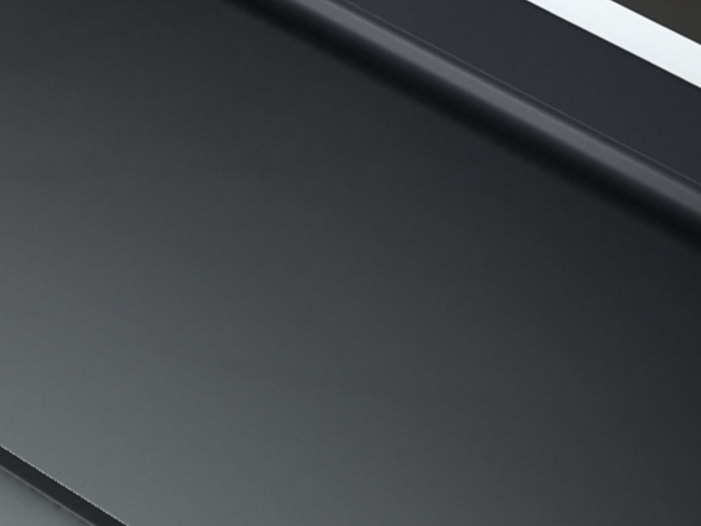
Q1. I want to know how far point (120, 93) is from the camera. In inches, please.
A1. It's about 11.9 in away.

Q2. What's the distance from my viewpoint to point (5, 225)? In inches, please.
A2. 14.5 in, roughly.

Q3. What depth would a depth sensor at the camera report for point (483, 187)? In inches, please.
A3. The camera is 10.3 in from point (483, 187).

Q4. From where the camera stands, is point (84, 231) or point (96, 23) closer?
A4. Point (96, 23).

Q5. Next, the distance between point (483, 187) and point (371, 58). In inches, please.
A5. roughly 0.9 in

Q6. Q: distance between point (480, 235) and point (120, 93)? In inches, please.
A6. Approximately 2.5 in.

